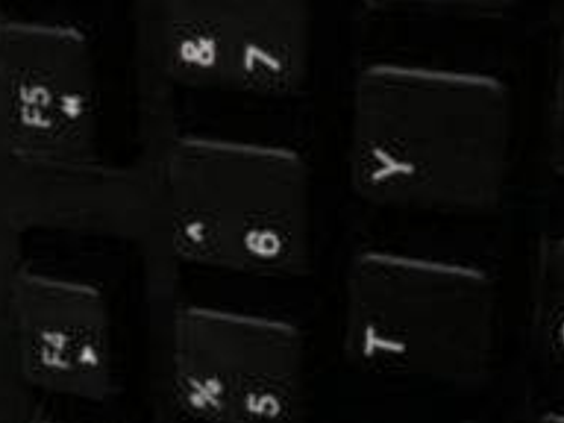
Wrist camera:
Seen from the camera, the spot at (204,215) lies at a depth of 4.2 inches.
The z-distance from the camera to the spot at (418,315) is 4.0 inches.
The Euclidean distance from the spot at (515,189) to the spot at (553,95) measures 0.4 inches.
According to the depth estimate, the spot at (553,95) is 3.9 inches from the camera.
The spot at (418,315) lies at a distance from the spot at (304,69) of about 1.0 inches.
